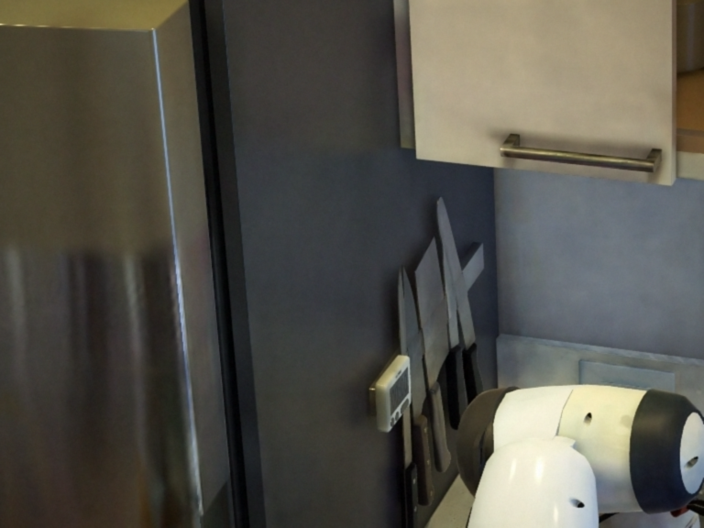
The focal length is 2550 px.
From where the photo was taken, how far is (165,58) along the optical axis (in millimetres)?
2274

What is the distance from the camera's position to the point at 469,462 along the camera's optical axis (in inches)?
85.07

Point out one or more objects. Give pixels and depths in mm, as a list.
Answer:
- bread knife [473,379]: 3120 mm
- timer [394,395]: 2826 mm
- cleaver [432,322]: 2965 mm

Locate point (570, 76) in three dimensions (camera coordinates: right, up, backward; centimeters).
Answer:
(23.1, 19.8, -269.2)

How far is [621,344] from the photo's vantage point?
3227 millimetres

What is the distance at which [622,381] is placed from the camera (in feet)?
10.55

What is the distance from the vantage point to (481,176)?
3133 millimetres

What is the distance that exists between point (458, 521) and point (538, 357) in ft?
0.93

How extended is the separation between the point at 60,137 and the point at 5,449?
351mm

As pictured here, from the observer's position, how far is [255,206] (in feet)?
8.04

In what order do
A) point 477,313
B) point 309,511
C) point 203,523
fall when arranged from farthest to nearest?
point 477,313 > point 309,511 > point 203,523

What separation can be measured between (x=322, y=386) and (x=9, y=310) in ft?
1.33

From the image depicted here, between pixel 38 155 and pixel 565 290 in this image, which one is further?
pixel 565 290

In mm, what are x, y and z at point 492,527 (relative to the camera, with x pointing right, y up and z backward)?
(113, -211, -2042)

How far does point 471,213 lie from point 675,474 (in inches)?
41.13

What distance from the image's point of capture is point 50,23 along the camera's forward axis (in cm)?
227.3

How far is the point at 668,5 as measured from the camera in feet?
8.58

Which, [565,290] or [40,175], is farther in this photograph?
[565,290]
